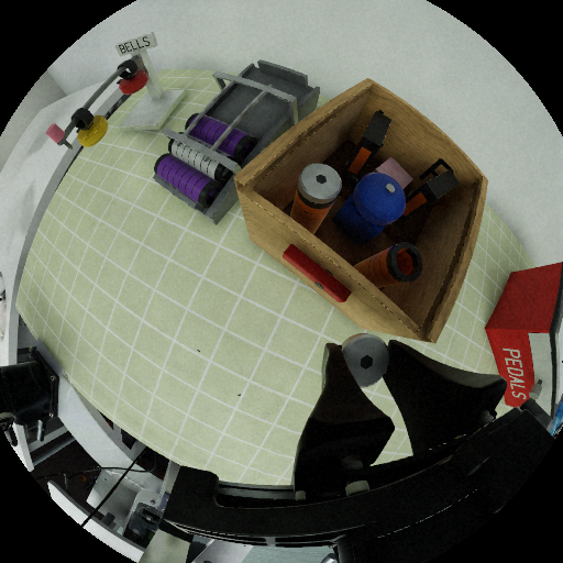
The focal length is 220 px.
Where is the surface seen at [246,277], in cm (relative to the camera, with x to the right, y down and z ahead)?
(-3.7, -0.4, 22.9)

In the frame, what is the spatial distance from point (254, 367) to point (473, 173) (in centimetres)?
30.8

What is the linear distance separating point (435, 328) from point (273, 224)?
12.5cm

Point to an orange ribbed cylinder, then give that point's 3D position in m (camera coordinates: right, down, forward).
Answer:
(408,260), at (0.101, -0.017, 0.153)

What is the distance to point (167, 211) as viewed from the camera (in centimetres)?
23.2

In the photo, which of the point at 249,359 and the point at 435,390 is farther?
the point at 249,359

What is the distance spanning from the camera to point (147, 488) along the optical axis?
234 millimetres

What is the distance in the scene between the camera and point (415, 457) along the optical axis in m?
0.03

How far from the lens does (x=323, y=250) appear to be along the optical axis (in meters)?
0.12

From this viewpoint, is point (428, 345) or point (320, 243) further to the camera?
point (428, 345)

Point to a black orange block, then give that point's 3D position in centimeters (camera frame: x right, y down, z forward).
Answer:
[412,207], at (12.9, -7.3, 17.9)

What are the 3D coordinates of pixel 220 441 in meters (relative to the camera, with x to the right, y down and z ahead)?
(-0.073, 0.191, 0.205)

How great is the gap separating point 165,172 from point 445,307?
276 mm

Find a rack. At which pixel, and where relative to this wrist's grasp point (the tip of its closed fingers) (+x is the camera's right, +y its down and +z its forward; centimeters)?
(268, 96), offset (-6.0, -26.4, 8.1)

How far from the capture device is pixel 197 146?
0.17 m

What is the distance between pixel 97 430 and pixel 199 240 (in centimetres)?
37.7

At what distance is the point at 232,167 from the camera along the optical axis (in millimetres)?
173

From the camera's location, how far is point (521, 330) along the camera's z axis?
165mm

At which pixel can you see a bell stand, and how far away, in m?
(166,102), 0.239 m

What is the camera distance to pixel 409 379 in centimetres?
8.4
